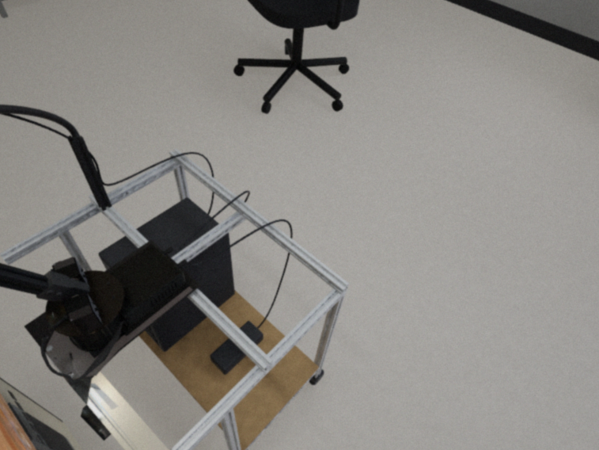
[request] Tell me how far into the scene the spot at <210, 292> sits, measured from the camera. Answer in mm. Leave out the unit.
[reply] 1090
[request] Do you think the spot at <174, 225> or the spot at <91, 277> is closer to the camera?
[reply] spot at <91, 277>
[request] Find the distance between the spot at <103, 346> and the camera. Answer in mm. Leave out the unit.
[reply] 659
